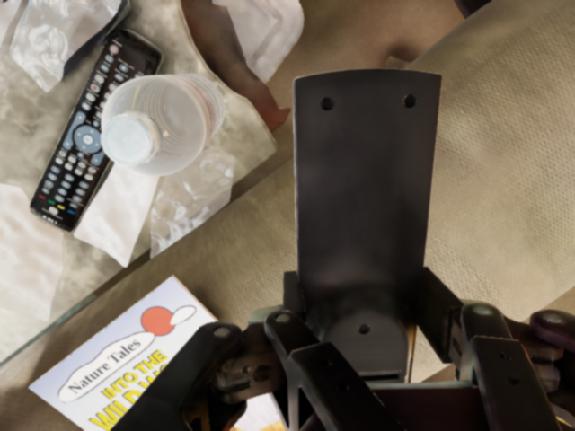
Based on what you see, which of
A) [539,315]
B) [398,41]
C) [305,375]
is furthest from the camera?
[398,41]

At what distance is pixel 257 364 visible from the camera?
11.5 cm

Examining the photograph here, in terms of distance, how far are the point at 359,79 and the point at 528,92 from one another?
209mm

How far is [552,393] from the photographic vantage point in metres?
0.117

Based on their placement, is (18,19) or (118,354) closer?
(118,354)

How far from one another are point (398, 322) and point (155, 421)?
0.319 ft

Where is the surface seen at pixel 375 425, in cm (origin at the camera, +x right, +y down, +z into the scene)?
(1.7, 3.9, 7.3)

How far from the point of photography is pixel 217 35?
55.2 cm

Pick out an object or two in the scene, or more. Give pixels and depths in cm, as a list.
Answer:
- universal remote (79,150): 36.9 cm
- clear plastic water bottle (185,127): 23.0 cm

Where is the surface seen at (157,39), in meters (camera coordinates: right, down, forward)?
(-0.121, -0.165, 0.363)

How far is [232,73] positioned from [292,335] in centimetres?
52.6

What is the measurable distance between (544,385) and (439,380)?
2.214 ft

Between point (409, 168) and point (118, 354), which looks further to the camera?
point (118, 354)

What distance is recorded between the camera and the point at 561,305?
656 mm

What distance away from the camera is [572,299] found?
2.147 ft

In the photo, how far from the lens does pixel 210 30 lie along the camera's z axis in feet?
1.800

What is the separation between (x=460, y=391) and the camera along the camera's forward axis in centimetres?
9.1

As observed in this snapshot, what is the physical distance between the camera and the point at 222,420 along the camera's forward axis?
0.111 metres
